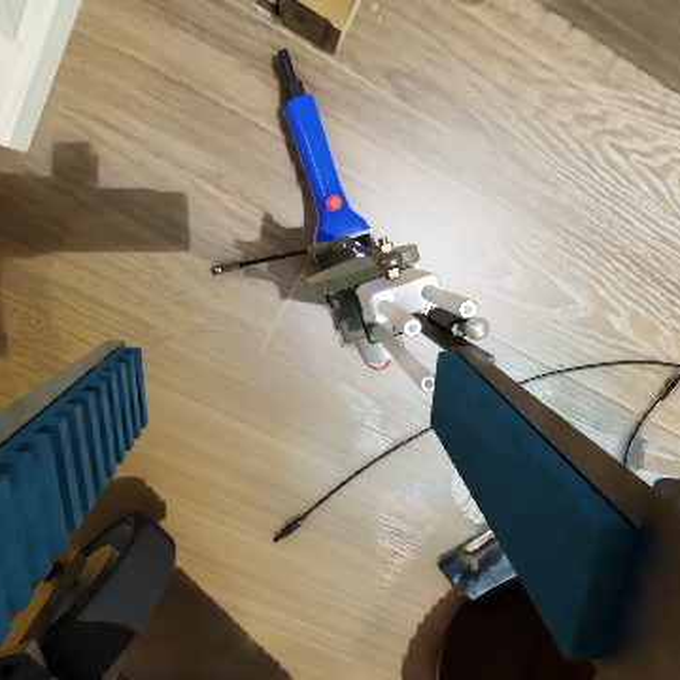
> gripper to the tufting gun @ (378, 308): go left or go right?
Right
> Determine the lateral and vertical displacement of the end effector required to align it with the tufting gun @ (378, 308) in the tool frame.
4.0 centimetres right, then 1.6 centimetres down
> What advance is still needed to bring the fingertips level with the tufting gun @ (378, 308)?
Approximately 12.8 centimetres
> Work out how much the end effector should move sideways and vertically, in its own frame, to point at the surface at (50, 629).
19.1 centimetres left, then 28.5 centimetres down
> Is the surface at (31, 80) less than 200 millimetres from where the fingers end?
No
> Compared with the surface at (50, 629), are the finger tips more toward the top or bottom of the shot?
Top
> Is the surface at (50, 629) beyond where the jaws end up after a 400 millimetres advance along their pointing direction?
No
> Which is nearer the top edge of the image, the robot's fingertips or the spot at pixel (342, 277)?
The spot at pixel (342, 277)
